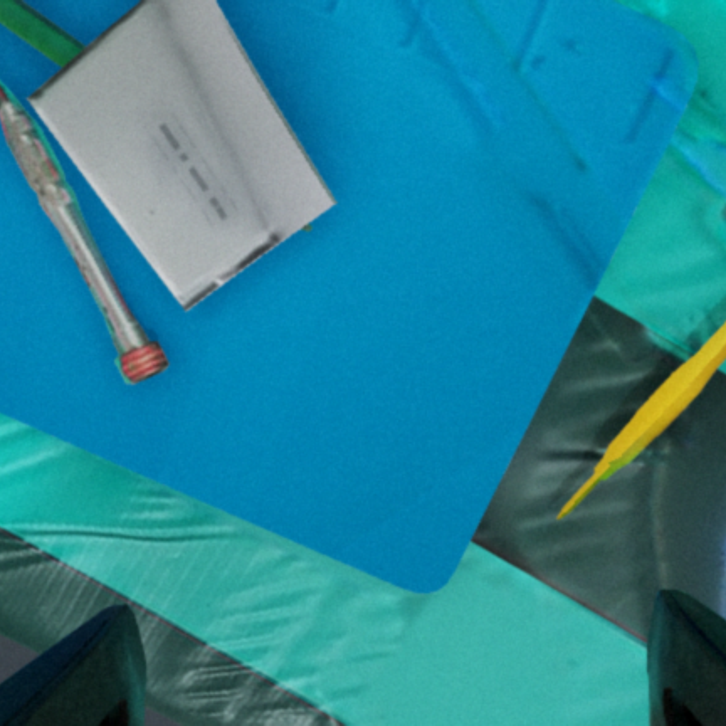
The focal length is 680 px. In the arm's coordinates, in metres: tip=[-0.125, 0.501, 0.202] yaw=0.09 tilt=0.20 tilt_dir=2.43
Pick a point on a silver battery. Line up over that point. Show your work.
Silver battery: at (204, 123)
Spot straight below the gripper: (444, 373)
Offset right in the picture ≈ -0.066 m
Offset up in the picture ≈ 0.076 m
Picture right, in the arm's axes = (cos(yaw), sin(yaw)) = (cos(0.09), sin(0.09)) = (0.996, 0.090)
Picture up, in the arm's axes = (-sin(yaw), cos(yaw)) = (-0.090, 0.996)
Move = offset right × picture right + offset up × picture up = -0.066 × (0.996, 0.090) + 0.076 × (-0.090, 0.996) = (-0.073, 0.070) m
Target = tip + move = (-0.125, 0.501) + (-0.073, 0.070) = (-0.198, 0.571) m
Distance to move = √((-0.073)² + 0.070²) = 0.101 m
Already lined up (within 0.02 m)? 0.101 ≥ 0.02, so no
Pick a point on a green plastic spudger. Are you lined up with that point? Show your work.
Green plastic spudger: at (49, 41)
Spot straight below the gripper: (444, 373)
Offset right in the picture ≈ -0.109 m
Offset up in the picture ≈ 0.100 m
Picture right, in the arm's axes = (cos(yaw), sin(yaw)) = (cos(0.09), sin(0.09)) = (0.996, 0.090)
Picture up, in the arm's axes = (-sin(yaw), cos(yaw)) = (-0.090, 0.996)
Move = offset right × picture right + offset up × picture up = -0.109 × (0.996, 0.090) + 0.100 × (-0.090, 0.996) = (-0.118, 0.090) m
Target = tip + move = (-0.125, 0.501) + (-0.118, 0.090) = (-0.243, 0.591) m
Distance to move = √((-0.118)² + 0.090²) = 0.148 m
Lined up (within 0.02 m)? 0.148 ≥ 0.02, so no
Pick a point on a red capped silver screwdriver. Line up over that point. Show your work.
Red capped silver screwdriver: at (59, 209)
Spot straight below the gripper: (444, 373)
Offset right in the picture ≈ -0.117 m
Offset up in the picture ≈ 0.054 m
Picture right, in the arm's axes = (cos(yaw), sin(yaw)) = (cos(0.09), sin(0.09)) = (0.996, 0.090)
Picture up, in the arm's axes = (-sin(yaw), cos(yaw)) = (-0.090, 0.996)
Move = offset right × picture right + offset up × picture up = -0.117 × (0.996, 0.090) + 0.054 × (-0.090, 0.996) = (-0.121, 0.043) m
Target = tip + move = (-0.125, 0.501) + (-0.121, 0.043) = (-0.246, 0.544) m
Distance to move = √((-0.121)² + 0.043²) = 0.128 m
Already lined up (within 0.02 m)? 0.128 ≥ 0.02, so no
